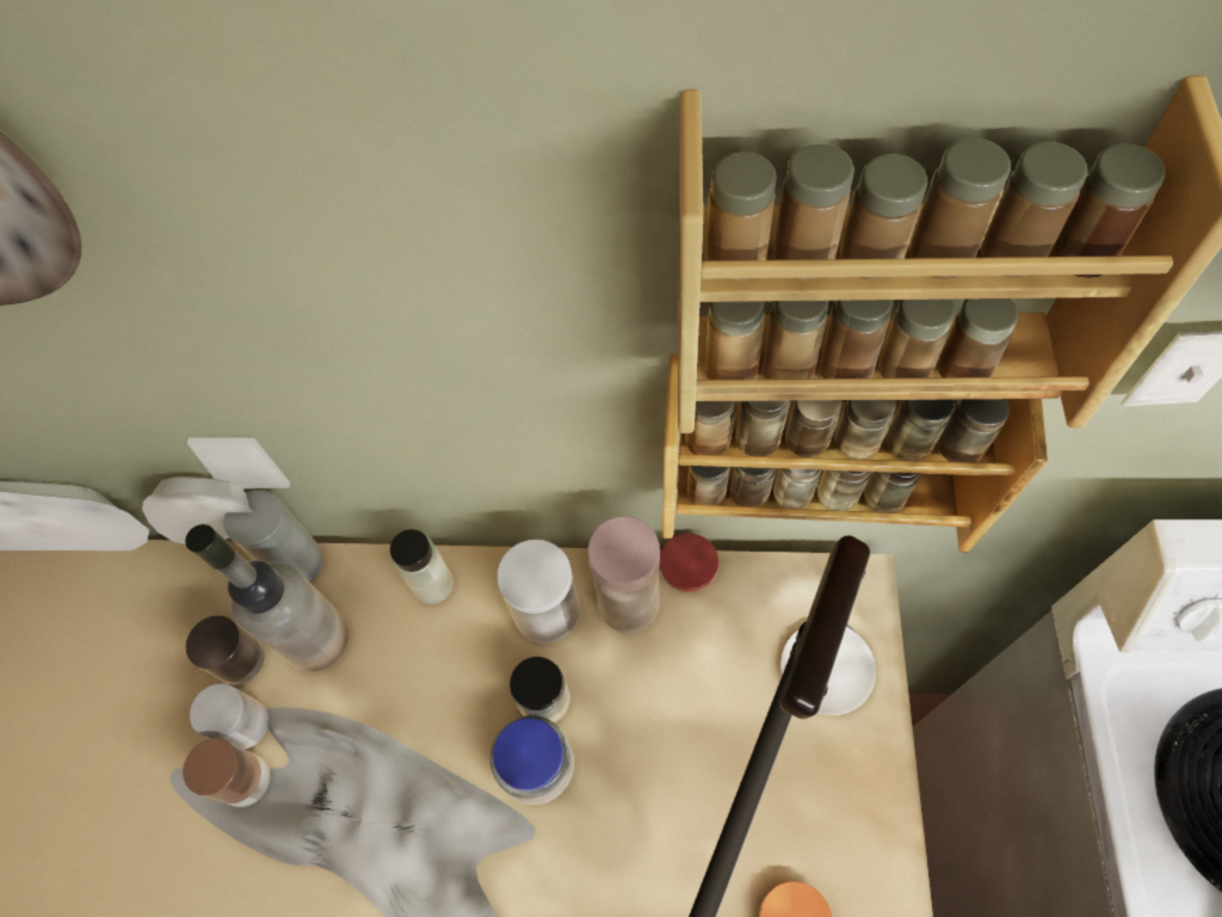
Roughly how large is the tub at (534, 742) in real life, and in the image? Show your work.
Real size ≈ 10.0 cm
Edge pixels: (501, 728), (563, 790)
Size in pixels = √((563 - 501)² + (790 - 728)²) = 88 px
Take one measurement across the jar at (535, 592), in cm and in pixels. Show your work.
Real size ≈ 8.2 cm
Edge pixels: (507, 606), (572, 575)
Size in pixels = √((572 - 507)² + (606 - 575)²) = 72 px
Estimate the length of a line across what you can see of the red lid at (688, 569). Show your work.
Real size ≈ 7.5 cm
Edge pixels: (688, 534), (688, 591)
Size in pixels = 591 - 534 = 57 px
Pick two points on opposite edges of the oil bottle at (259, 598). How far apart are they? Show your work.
Real size ≈ 8.2 cm
Edge pixels: (236, 622), (292, 566)
Size in pixels = √((292 - 236)² + (622 - 566)²) = 79 px
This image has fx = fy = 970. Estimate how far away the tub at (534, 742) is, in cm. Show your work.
Depth = focal length × real size / size in pixels = 970 × 10.0 / 88 = 110.2 cm
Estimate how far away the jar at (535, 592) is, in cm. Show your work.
Depth = focal length × real size / size in pixels = 970 × 8.2 / 72 = 110.5 cm
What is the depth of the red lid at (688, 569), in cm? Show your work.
Depth = focal length × real size / size in pixels = 970 × 7.5 / 57 = 127.6 cm
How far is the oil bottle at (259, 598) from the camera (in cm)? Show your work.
Depth = focal length × real size / size in pixels = 970 × 8.2 / 79 = 100.7 cm
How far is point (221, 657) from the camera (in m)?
1.123
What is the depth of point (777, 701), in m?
0.909
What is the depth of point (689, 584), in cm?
120.6
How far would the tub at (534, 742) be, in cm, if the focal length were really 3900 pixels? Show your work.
Depth = focal length × real size / size in pixels = 3900 × 10.0 / 88 = 443.2 cm
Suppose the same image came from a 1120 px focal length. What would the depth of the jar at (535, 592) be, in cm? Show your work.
Depth = focal length × real size / size in pixels = 1120 × 8.2 / 72 = 127.6 cm
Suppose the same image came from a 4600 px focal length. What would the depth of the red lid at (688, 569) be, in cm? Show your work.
Depth = focal length × real size / size in pixels = 4600 × 7.5 / 57 = 605.3 cm
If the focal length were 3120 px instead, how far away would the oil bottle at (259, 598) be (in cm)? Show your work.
Depth = focal length × real size / size in pixels = 3120 × 8.2 / 79 = 323.8 cm
